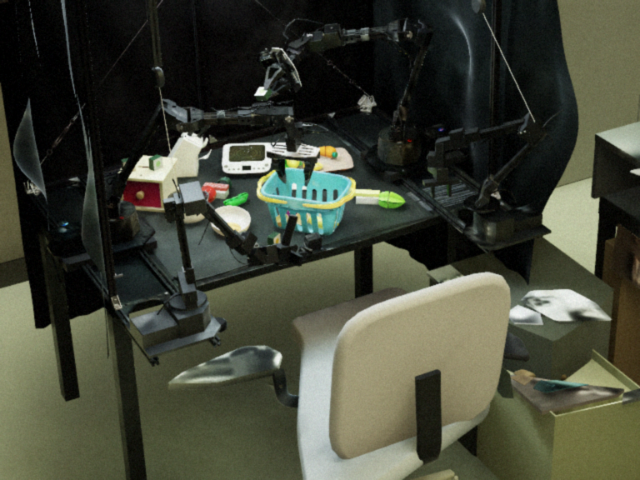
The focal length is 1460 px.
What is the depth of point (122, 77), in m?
4.456
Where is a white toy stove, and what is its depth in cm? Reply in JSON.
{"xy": [260, 164], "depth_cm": 452.8}
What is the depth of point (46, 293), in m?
4.693
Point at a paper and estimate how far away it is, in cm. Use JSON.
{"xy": [535, 318], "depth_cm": 419.8}
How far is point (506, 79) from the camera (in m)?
4.171
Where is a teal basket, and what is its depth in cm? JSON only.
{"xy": [346, 190], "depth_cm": 416.3}
